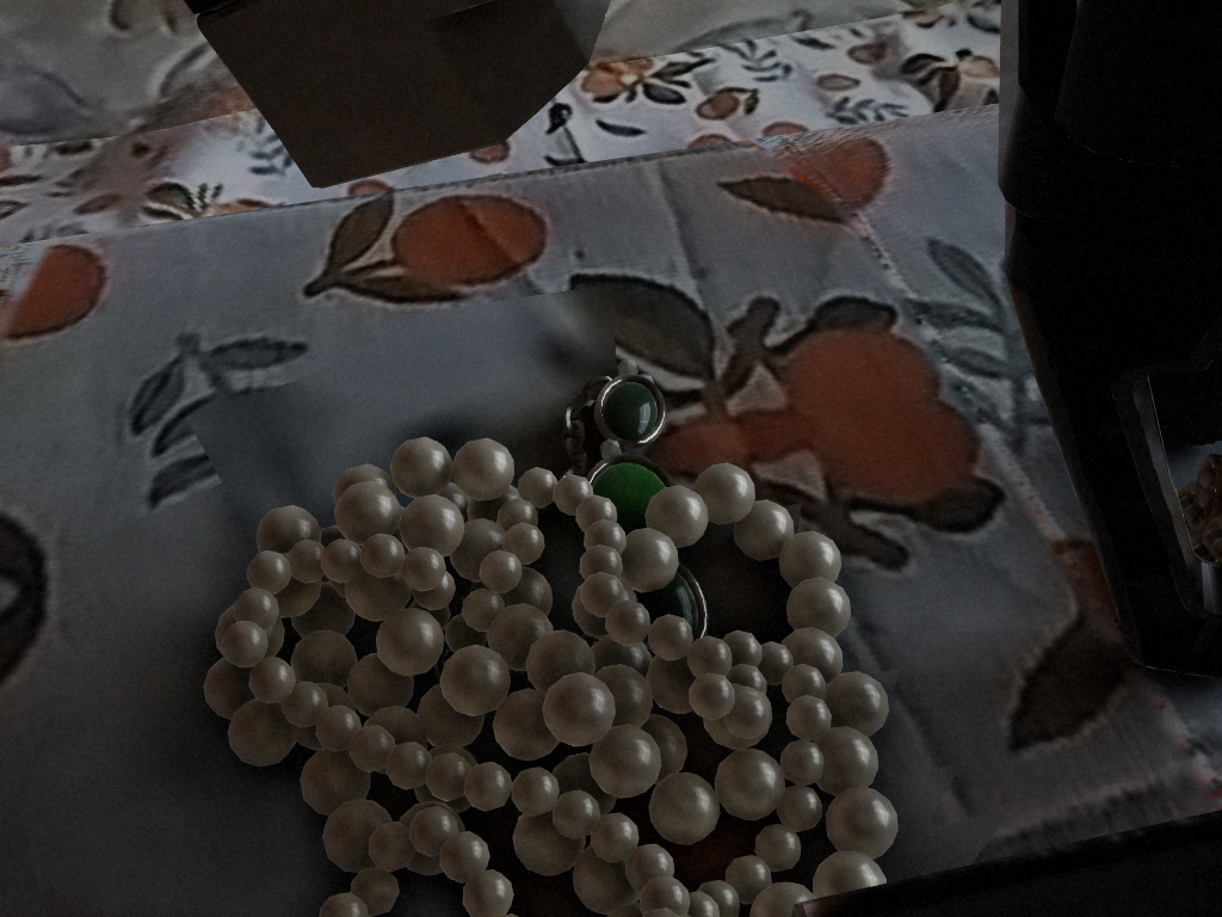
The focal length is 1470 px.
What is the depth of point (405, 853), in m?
0.14
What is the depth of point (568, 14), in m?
0.13
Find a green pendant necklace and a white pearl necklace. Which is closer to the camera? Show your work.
Green pendant necklace: pixel (630, 394), depth ≈ 18.8 cm
White pearl necklace: pixel (717, 653), depth ≈ 15.1 cm
Comparison: 15.1 < 18.8
Closer to the camera: white pearl necklace
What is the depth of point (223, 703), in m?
0.16
